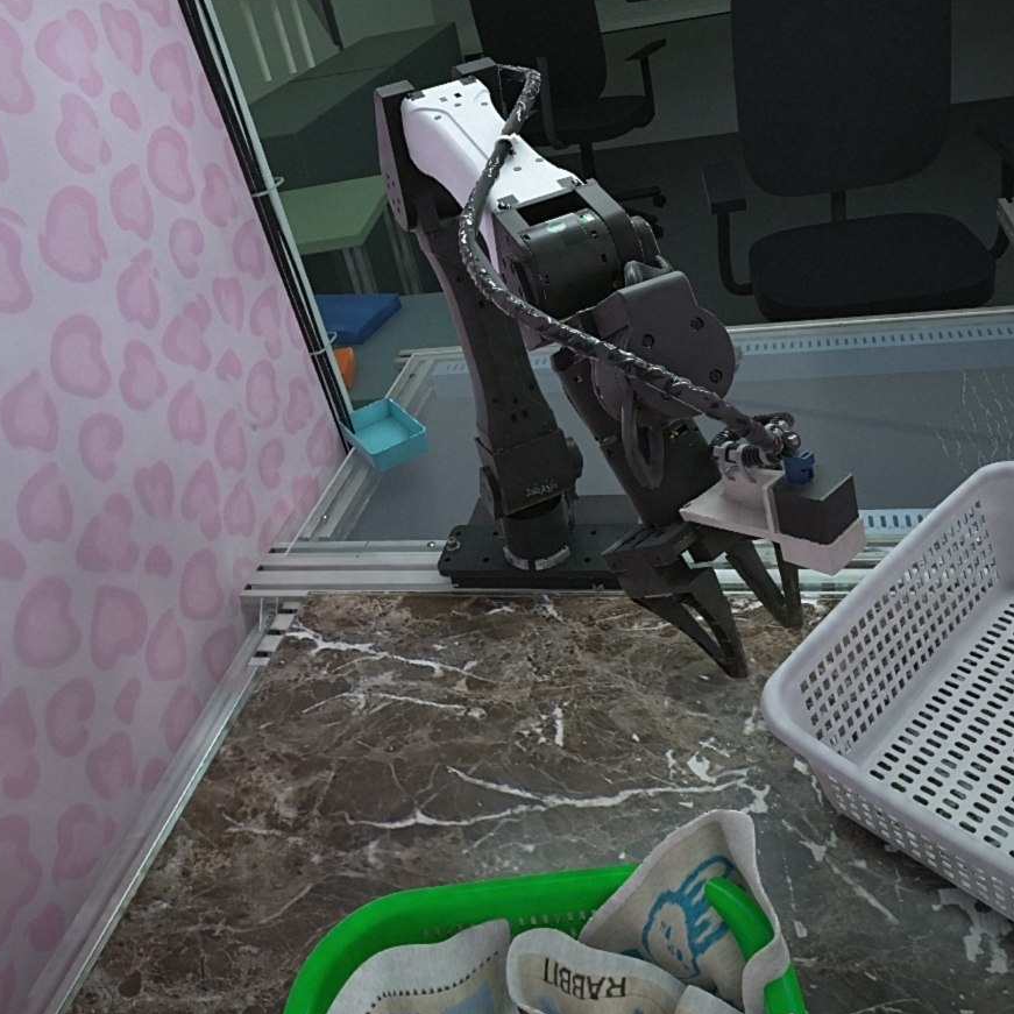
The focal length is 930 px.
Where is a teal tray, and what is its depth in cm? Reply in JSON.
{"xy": [395, 426], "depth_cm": 120.6}
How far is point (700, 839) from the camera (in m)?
0.512
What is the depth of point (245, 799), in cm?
74.6
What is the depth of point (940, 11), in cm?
199.5
